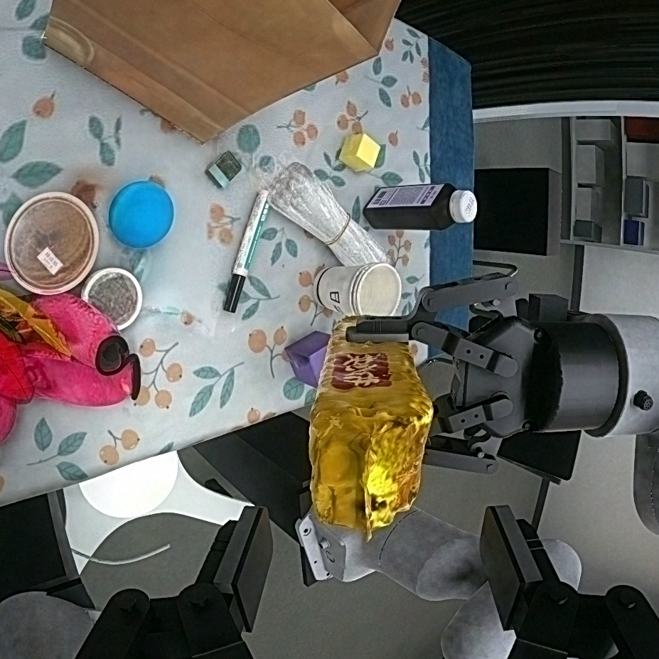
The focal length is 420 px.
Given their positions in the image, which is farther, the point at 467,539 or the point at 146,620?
the point at 467,539

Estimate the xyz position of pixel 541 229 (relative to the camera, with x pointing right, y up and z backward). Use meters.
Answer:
(0.992, 0.487, -1.764)

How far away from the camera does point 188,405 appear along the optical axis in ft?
1.487

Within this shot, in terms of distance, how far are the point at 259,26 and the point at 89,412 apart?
14.78 inches

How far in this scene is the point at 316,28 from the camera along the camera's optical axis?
0.680 ft

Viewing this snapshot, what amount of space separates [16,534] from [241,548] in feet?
1.826

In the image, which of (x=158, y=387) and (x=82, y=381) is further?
(x=158, y=387)

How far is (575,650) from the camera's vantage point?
7.0 cm

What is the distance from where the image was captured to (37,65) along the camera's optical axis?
27.5 cm

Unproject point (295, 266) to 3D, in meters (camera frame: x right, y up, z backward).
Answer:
(-0.043, 0.079, -0.520)

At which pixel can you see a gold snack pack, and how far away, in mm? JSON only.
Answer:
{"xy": [356, 489], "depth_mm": 149}

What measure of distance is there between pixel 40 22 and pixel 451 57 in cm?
66.4

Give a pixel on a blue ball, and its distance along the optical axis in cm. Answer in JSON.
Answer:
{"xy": [143, 214], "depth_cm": 32.9}

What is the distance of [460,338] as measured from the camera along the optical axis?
0.769ft

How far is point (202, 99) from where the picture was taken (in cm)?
32.2

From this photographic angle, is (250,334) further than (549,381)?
Yes

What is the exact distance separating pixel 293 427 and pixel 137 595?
701 mm

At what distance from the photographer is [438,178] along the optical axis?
676 millimetres

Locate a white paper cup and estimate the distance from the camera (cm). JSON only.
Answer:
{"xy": [338, 288], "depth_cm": 49.6}

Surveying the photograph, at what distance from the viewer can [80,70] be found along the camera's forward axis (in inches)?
12.01
